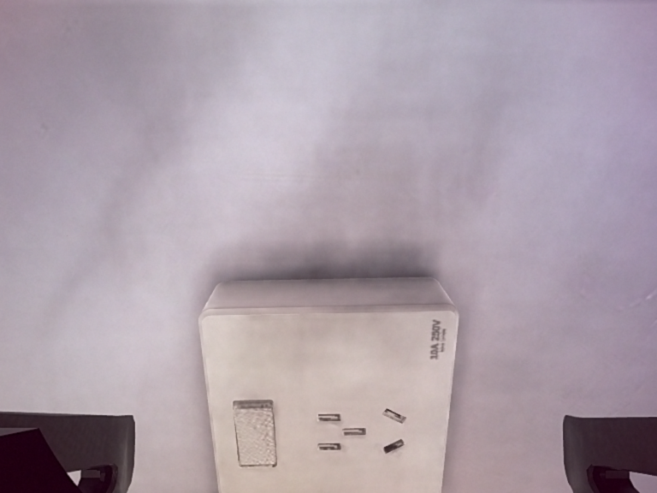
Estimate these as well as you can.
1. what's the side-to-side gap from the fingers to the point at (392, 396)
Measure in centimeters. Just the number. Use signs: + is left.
-1.9
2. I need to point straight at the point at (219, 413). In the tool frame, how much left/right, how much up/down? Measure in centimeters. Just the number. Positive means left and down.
[4.1, 1.1]
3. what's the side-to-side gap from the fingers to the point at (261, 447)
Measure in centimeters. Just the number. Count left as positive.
2.7
